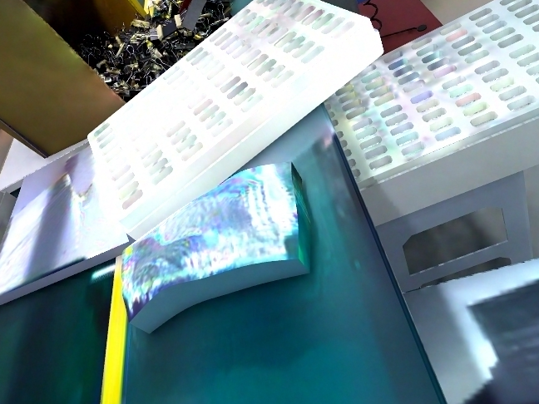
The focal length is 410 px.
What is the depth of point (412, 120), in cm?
74.8
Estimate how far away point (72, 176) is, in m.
0.849
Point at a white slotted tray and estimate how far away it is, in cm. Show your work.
Pixel: (219, 85)
Endpoints: (108, 194), (341, 8)
Size in pixels = √((341 − 108)² + (194 − 8)²) = 298 px
Physical size ≈ 48.1 cm
Distance from the camera = focal length × physical size / size in pixels = 410 × 48.1 / 298 = 66.2 cm
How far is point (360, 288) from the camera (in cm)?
45.1
